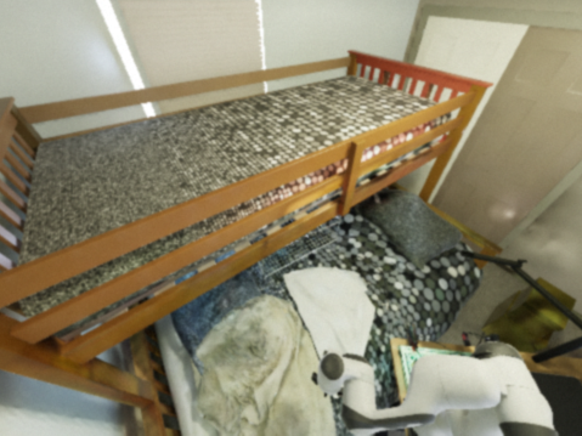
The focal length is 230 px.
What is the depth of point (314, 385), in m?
1.085
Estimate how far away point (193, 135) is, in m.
1.102
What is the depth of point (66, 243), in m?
0.637
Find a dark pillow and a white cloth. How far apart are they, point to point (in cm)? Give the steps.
Dark pillow: at (401, 222), depth ≈ 172.5 cm
White cloth: at (339, 300), depth ≈ 141.6 cm
Difference in the image plane ≈ 68.0 cm
Depth difference = 172.5 - 141.6 = 30.9 cm
Total distance = √(difference in the image plane² + depth difference²) = √(68.0² + 30.9²) = 74.7 cm
